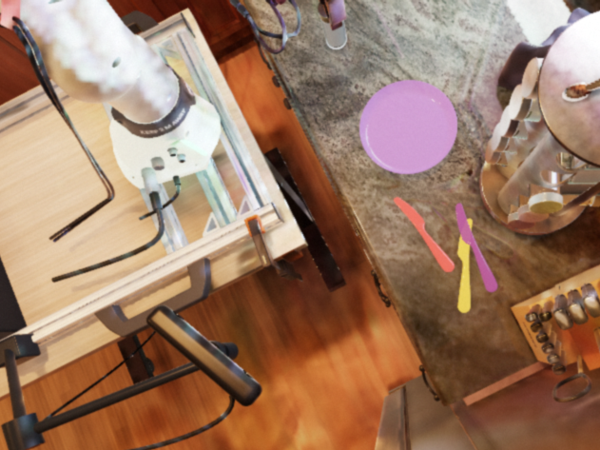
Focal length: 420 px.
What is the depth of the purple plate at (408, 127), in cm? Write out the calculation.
Actual span ≈ 18.5 cm
Edges: (373, 161), (443, 92)
Span in the image = √((443 - 373)² + (161 - 92)²) = 98 px
Distance from the camera = focal length × actual span / span in the image = 420 × 18.5 / 98 = 79.3 cm
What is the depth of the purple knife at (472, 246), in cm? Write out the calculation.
Actual span ≈ 17.1 cm
Edges: (455, 207), (493, 292)
Span in the image = √((493 - 455)² + (292 - 207)²) = 93 px
Distance from the camera = focal length × actual span / span in the image = 420 × 17.1 / 93 = 77.2 cm
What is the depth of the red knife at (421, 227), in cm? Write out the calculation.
Actual span ≈ 17.1 cm
Edges: (399, 197), (452, 271)
Span in the image = √((452 - 399)² + (271 - 197)²) = 91 px
Distance from the camera = focal length × actual span / span in the image = 420 × 17.1 / 91 = 78.9 cm
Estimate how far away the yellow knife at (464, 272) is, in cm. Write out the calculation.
Actual span ≈ 13.4 cm
Edges: (464, 240), (464, 313)
Span in the image = 313 - 240 = 73 px
Distance from the camera = focal length × actual span / span in the image = 420 × 13.4 / 73 = 77.1 cm
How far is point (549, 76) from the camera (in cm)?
45.9
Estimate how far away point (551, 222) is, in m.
0.749
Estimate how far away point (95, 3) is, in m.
0.483
